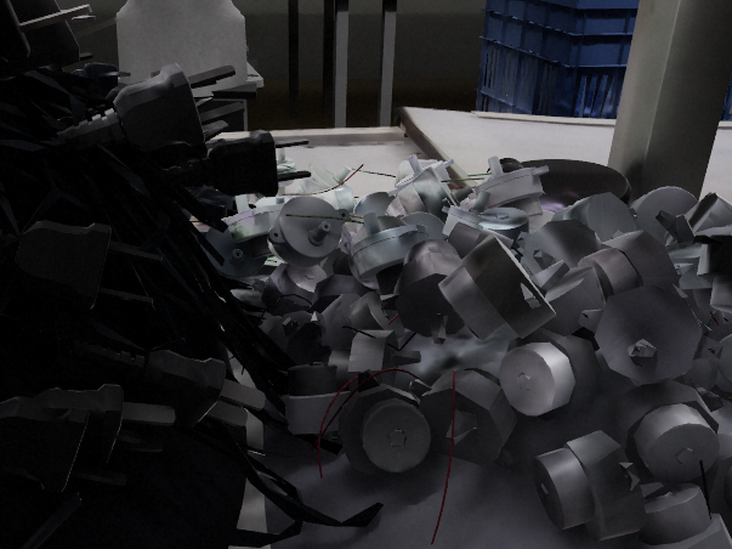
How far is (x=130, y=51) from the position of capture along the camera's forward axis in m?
0.857

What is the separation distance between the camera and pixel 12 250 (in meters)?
0.202

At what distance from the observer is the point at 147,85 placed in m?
0.223

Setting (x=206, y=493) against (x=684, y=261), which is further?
(x=684, y=261)

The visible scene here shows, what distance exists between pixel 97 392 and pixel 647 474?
0.182 meters

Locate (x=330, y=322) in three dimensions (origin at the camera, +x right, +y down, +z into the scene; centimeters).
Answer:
(-1.5, 2.0, 31.2)

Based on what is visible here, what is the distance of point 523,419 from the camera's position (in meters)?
0.264

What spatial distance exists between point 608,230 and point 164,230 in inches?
7.34

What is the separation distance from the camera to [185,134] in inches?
9.08

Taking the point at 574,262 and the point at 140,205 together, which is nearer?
the point at 140,205

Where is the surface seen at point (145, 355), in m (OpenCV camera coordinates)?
(-0.069, 0.025, 0.230)

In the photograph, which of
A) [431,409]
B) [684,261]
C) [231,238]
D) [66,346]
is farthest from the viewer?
[231,238]

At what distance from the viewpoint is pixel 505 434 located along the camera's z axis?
0.250 meters

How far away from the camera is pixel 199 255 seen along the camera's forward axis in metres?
0.276

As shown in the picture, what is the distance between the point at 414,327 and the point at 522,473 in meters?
0.071

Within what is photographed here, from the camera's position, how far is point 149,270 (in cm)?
26.0

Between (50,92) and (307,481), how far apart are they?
0.164 metres

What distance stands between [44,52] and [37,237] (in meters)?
0.050

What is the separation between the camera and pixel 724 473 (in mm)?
245

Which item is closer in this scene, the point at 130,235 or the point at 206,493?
the point at 130,235

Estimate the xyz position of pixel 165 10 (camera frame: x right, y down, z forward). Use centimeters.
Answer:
(-22.2, -29.2, 82.0)

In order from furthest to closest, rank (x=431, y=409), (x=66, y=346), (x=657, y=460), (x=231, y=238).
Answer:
(x=231, y=238) > (x=431, y=409) > (x=657, y=460) > (x=66, y=346)

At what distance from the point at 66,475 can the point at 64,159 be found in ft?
0.301
